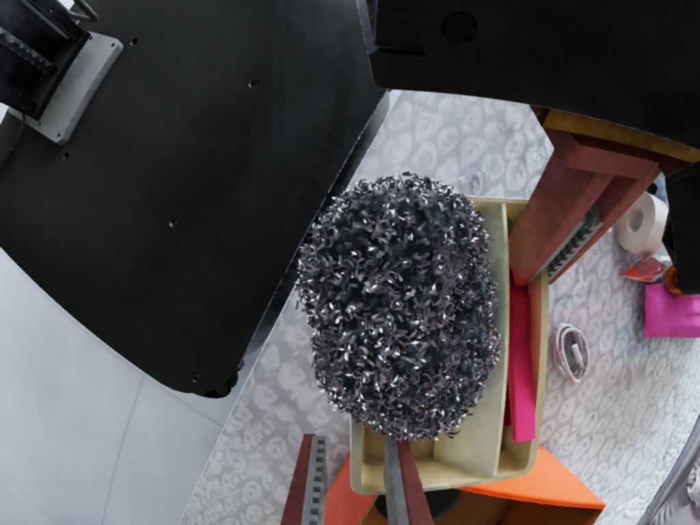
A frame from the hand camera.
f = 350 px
Given the gripper's current pointing direction, how far ahead of the fingertips is point column 260, row 182?
A: 29.4 cm
B: 58.8 cm
-> A
Which way should you move, and how far in each direction, so you point directly at the orange snack packet?
A: left 28.6 cm and up 2.1 cm
B: right 28.6 cm and down 2.1 cm
C: left 28.6 cm and down 2.1 cm
D: right 28.6 cm and up 2.1 cm
-> D
The white coiled cable vs. point column 529, row 253 — which is nearer the gripper?
A: point column 529, row 253
B: the white coiled cable
-> A
What vertical correction in the tool frame aligns the tool tip with point column 260, row 182?
A: down 8.5 cm
B: up 8.5 cm
-> B
is point column 260, row 182 on the gripper's right side
A: No
B: Yes
-> A
how far forward along the tool axis is the orange snack packet relative to the finger tips
A: 7.1 cm
B: 3.3 cm
C: 15.2 cm
D: 32.7 cm
-> C
With 14 cm more along my pointing direction, would I still be short of point column 160, row 377?
A: No
B: Yes
-> B
